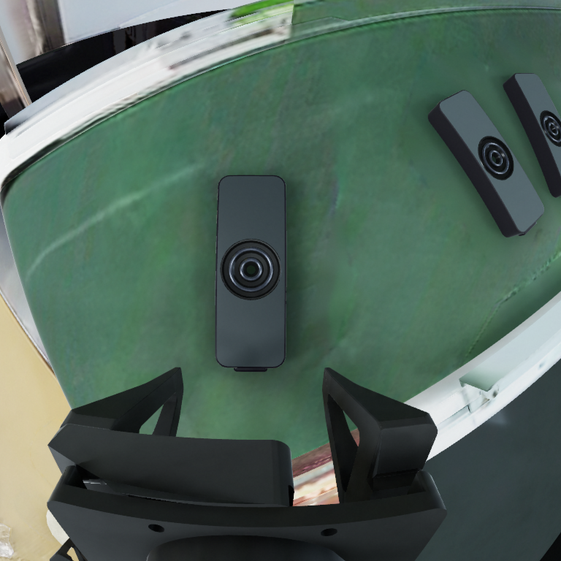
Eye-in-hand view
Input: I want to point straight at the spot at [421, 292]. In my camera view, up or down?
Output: up
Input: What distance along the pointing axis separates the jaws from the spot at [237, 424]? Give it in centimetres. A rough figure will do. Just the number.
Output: 4
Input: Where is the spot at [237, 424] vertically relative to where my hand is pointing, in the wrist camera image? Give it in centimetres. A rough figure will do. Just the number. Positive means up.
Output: -7
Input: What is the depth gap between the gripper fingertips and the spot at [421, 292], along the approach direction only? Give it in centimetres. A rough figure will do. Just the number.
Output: 8
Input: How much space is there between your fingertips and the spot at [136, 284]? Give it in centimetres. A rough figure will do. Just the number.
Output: 12
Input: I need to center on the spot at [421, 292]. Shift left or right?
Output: right
